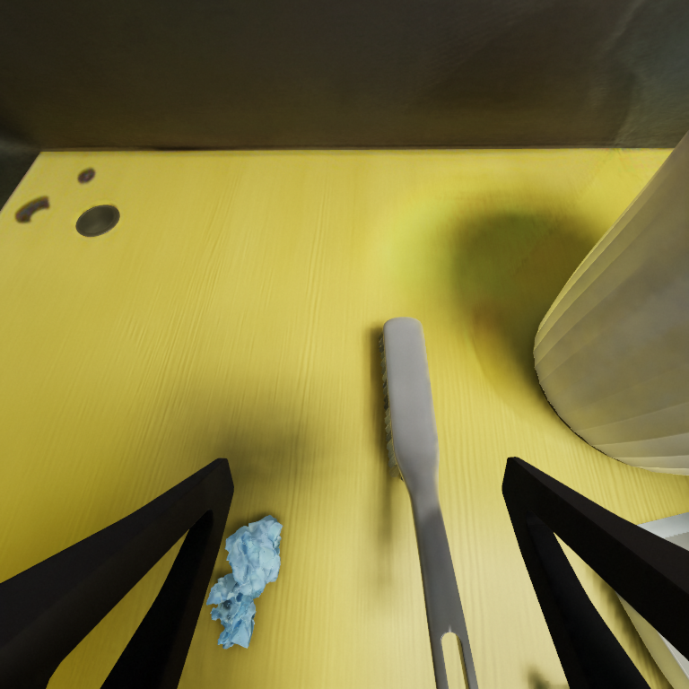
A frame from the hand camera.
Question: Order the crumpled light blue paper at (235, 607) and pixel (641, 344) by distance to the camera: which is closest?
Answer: Pixel (641, 344) is nearer the lens.

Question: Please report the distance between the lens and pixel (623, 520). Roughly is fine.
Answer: Approximately 6 cm.

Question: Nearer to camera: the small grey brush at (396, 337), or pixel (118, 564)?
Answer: Pretty sure it's pixel (118, 564).

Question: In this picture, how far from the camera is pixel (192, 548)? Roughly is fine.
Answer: It's about 9 cm away.

